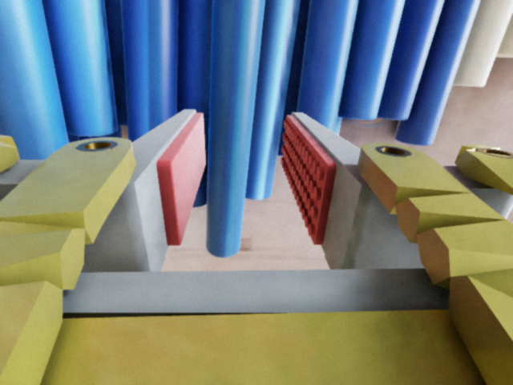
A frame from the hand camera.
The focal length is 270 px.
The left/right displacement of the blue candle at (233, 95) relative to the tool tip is 0.4 cm to the left.
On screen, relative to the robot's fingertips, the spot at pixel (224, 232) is lower.
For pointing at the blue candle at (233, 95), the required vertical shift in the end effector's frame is up.
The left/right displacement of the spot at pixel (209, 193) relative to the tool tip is 2.0 cm to the left.
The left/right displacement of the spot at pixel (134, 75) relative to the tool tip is 4.7 cm to the left.
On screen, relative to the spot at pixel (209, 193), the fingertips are higher.
